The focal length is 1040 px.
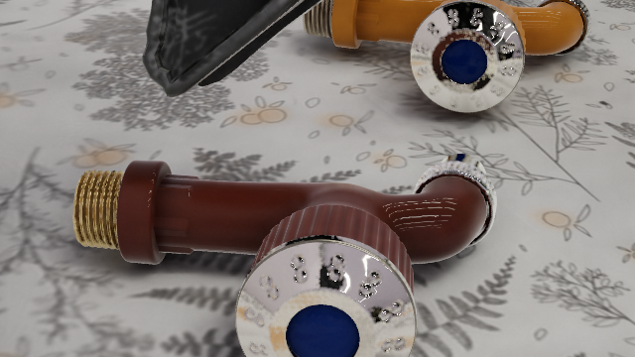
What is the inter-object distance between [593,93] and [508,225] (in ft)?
0.346

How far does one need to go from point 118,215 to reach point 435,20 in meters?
0.139

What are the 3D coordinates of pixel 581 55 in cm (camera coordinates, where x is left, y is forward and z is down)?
(-10.6, 41.7, -4.9)

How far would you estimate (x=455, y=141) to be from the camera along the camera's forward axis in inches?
13.69

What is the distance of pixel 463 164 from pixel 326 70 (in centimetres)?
12.5

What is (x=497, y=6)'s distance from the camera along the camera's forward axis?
356 millimetres

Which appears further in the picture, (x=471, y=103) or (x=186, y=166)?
(x=471, y=103)

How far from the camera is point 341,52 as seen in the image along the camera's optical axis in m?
0.416

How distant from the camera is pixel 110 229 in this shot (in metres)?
0.268

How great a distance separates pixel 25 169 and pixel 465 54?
147 mm

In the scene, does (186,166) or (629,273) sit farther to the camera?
(186,166)

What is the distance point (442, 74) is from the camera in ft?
1.150

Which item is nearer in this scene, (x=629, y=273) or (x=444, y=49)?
(x=629, y=273)

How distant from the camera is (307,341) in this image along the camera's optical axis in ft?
0.708

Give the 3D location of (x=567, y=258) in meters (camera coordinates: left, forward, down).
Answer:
(-0.069, 0.286, 0.022)

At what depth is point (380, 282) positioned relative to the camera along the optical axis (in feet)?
0.702

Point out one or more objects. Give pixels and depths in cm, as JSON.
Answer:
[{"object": "brown water faucet", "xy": [303, 296], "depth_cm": 21.2}]

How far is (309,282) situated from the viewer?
0.212m
